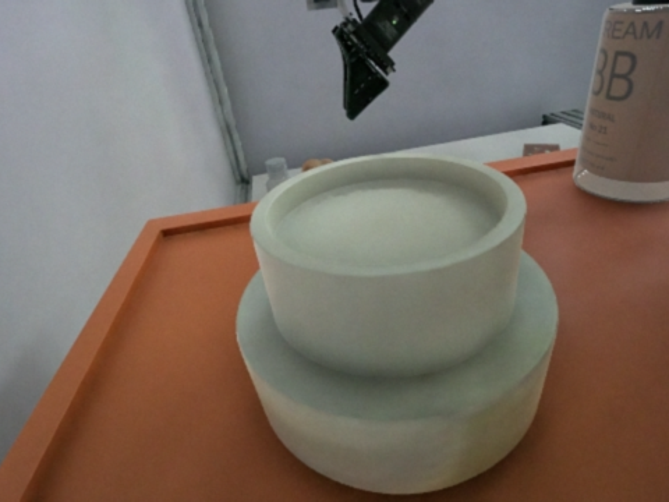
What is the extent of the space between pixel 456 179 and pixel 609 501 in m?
0.061

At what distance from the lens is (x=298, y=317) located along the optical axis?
0.061m

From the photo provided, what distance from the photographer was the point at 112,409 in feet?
0.307

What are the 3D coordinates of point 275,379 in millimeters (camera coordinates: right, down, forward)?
(-9, 20, 63)

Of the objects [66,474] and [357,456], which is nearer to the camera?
[357,456]

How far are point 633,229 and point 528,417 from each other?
0.093 metres

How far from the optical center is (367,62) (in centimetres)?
56.3

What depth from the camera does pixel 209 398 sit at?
3.63 inches

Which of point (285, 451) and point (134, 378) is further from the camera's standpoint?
point (134, 378)

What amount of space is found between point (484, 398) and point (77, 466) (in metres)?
0.080

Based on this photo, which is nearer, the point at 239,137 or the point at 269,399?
the point at 269,399

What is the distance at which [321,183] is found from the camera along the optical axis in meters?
0.085

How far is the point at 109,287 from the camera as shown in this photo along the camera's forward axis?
0.131 metres

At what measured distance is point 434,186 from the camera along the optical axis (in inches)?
3.25

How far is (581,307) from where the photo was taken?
3.90 inches

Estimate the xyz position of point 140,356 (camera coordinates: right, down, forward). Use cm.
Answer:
(-5.0, 2.7, 10.7)
